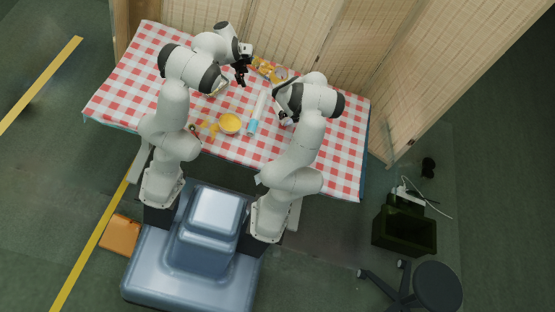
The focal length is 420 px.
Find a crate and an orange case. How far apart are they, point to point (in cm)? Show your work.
Crate: at (387, 225), depth ≈ 296.8 cm
Orange case: at (114, 235), depth ≈ 239.5 cm
Difference across the image ≈ 171.2 cm
Depth difference = 296.8 - 239.5 = 57.3 cm
Total distance = sqrt(difference across the image^2 + depth difference^2) = sqrt(171.2^2 + 57.3^2) = 180.5 cm
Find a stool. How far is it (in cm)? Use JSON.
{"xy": [439, 287], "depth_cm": 228.1}
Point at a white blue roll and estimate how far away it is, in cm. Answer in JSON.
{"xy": [250, 128], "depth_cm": 209.4}
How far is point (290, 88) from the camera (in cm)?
150.5
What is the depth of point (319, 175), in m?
1.645
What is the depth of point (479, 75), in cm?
234.2
